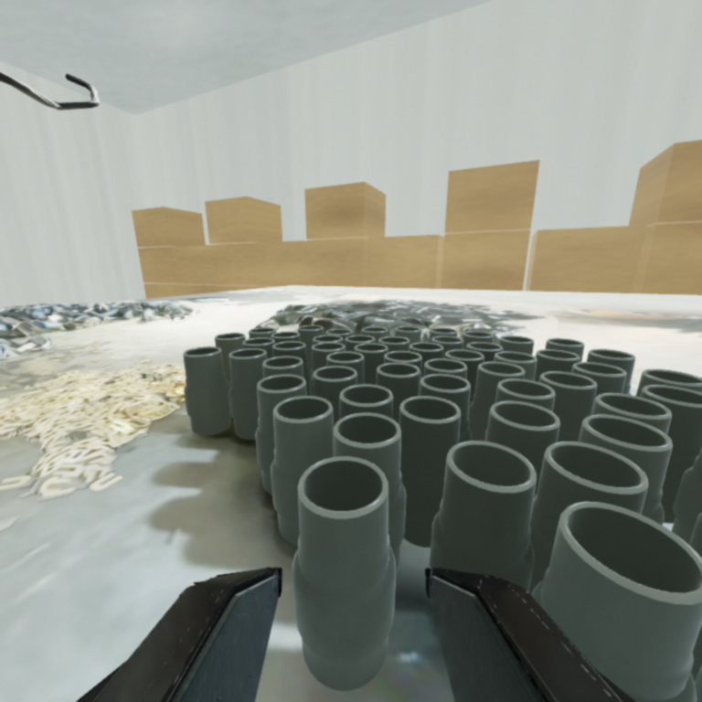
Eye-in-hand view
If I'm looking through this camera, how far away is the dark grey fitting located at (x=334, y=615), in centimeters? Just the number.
6.8
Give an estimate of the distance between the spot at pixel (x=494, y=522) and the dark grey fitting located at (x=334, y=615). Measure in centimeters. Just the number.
4.1
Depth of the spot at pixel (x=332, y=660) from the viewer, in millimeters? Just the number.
71
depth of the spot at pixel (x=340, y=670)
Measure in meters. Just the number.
0.074
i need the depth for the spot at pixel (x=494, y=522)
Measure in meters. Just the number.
0.073
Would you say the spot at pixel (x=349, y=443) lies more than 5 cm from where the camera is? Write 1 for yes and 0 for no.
1
